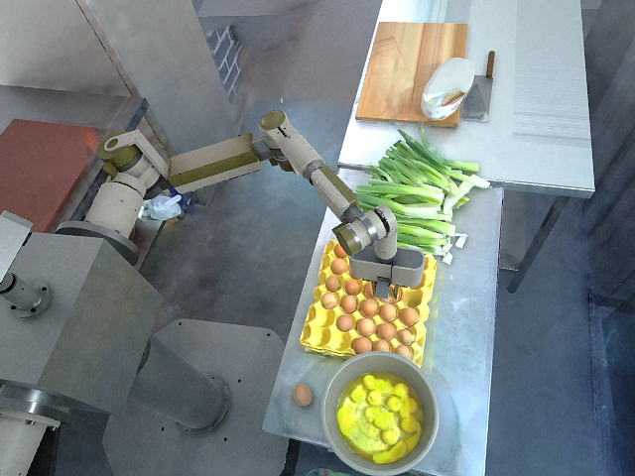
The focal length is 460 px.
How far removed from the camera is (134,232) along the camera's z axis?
2.143 meters

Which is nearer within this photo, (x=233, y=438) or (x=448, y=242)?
(x=448, y=242)

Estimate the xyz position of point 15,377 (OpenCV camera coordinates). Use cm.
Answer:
(-47.8, 22.0, 72.1)

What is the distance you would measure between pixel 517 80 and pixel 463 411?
1.115 m

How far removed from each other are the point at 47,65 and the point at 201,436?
150.0 cm

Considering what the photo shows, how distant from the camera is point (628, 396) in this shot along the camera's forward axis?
4.907 ft

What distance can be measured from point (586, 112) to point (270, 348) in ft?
4.244

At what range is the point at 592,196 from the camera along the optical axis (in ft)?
6.395

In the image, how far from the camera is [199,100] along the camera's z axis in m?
2.217

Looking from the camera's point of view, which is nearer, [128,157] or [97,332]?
[97,332]

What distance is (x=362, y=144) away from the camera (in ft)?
4.874

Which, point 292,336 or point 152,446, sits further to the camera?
point 152,446

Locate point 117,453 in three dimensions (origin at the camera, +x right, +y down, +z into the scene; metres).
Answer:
(-0.649, 0.701, 1.481)

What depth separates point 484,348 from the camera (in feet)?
3.605

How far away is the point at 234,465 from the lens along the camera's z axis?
4.659 ft

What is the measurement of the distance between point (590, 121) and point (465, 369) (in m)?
1.555

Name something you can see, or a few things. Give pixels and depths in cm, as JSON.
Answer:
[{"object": "pale leek stalk", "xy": [464, 189], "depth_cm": 129.0}, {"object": "yellow egg tray", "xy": [323, 339], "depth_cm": 114.0}, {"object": "steel cleaver", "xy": [476, 113], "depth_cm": 148.9}, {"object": "bowl", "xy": [373, 406], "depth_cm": 104.1}]

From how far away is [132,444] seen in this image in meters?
1.490
